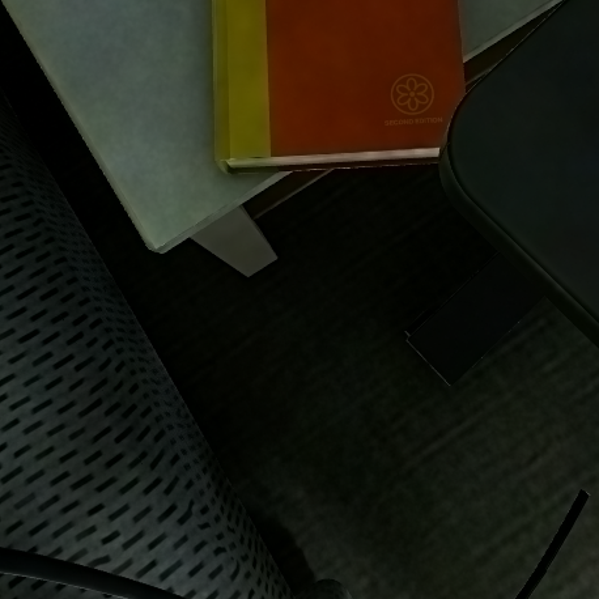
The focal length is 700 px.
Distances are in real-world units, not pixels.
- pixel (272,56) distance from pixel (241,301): 0.512 m.
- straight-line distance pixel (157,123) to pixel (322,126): 0.127 m.
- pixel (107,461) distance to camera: 0.505 m.
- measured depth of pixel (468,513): 0.893 m.
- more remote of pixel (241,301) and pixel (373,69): Pixel (241,301).
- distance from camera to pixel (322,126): 0.435 m.
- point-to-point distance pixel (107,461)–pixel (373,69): 0.324 m.
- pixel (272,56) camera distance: 0.439 m.
